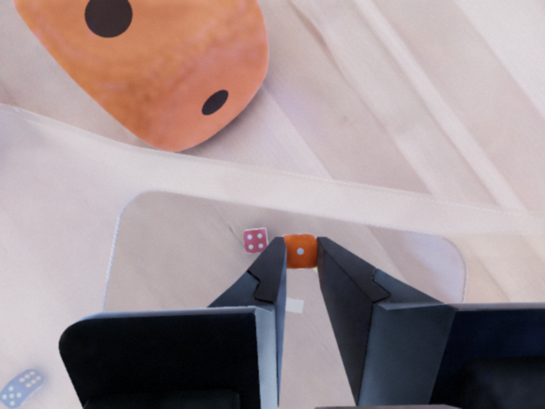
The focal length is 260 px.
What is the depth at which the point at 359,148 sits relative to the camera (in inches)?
6.84

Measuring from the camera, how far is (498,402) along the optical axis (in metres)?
0.03

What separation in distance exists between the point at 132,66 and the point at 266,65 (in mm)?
72

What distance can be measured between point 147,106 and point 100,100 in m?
0.02

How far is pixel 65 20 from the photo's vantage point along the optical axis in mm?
92

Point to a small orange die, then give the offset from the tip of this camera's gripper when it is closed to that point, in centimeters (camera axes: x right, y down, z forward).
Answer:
(305, 252), offset (0.2, 0.0, -0.8)

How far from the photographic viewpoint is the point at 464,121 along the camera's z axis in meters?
0.17

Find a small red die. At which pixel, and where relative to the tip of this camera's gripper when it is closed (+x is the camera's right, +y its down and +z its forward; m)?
[250, 242], offset (-0.024, 0.003, 0.042)

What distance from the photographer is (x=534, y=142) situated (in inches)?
6.89

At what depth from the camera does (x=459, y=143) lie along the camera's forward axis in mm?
175

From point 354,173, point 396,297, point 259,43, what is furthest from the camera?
point 354,173

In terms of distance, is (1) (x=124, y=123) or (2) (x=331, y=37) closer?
(1) (x=124, y=123)

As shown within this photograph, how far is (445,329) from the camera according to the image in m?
0.04

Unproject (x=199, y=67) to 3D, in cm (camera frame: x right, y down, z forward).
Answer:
(-2.9, -5.4, 10.2)

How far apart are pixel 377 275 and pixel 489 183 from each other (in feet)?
0.52

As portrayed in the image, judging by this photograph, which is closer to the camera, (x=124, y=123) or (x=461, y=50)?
(x=124, y=123)

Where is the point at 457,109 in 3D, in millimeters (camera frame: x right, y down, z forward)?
(125, -64, 175)

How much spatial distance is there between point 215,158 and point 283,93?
2.50 inches

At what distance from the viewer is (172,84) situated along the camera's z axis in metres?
0.10
